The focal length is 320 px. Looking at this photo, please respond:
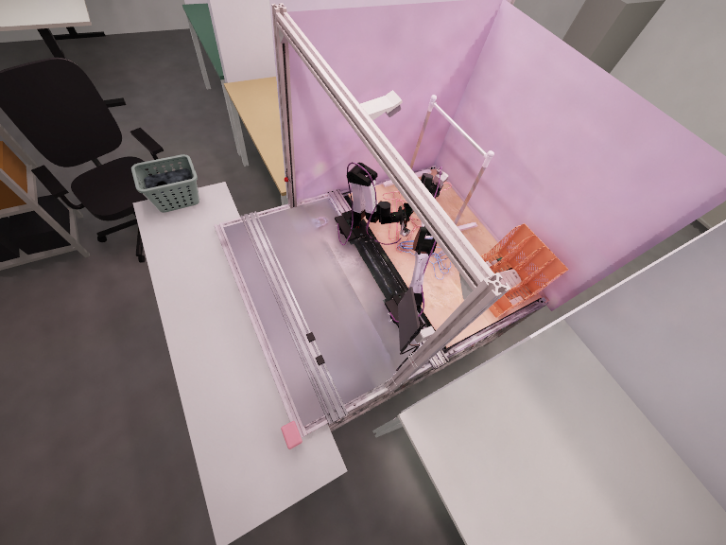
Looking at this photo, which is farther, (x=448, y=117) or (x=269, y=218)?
(x=269, y=218)

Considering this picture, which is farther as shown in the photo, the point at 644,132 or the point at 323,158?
the point at 323,158

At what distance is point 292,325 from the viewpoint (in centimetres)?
154.0

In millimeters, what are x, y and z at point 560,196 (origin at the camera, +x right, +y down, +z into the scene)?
(969, -374, 1580)

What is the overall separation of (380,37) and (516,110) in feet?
2.53

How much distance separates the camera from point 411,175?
2.508ft

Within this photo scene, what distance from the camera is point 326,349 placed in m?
1.51

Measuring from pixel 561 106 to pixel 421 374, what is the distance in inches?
63.09

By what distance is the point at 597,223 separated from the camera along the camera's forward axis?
1467 mm

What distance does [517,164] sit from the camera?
172.7cm

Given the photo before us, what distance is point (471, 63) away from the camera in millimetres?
1724

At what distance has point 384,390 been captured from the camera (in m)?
1.46

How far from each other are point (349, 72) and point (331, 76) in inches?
22.47

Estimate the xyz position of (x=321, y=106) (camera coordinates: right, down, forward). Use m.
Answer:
(-0.192, -0.774, 1.501)

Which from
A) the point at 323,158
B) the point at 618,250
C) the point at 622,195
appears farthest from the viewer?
the point at 323,158

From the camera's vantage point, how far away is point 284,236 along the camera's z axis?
5.906 feet

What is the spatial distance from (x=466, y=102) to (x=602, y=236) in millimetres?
1048
